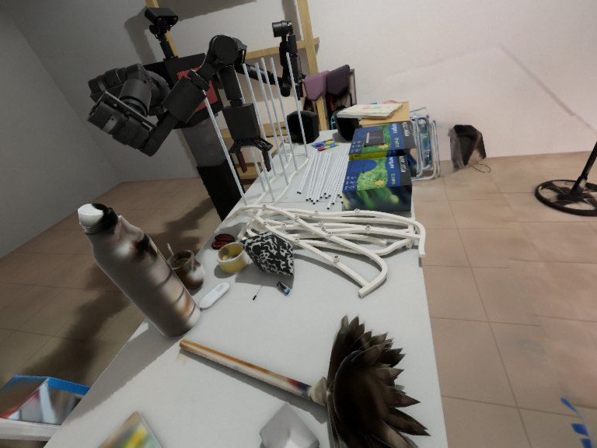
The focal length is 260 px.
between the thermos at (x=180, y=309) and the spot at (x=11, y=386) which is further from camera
spot at (x=11, y=386)
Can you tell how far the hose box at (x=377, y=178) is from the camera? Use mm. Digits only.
902
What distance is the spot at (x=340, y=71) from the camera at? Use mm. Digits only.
2090
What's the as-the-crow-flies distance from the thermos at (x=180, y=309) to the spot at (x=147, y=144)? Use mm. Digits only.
434
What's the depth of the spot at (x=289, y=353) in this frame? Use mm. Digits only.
573
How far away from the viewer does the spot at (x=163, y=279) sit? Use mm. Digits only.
601
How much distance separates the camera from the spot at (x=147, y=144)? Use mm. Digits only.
714
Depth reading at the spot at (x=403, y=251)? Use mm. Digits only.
734
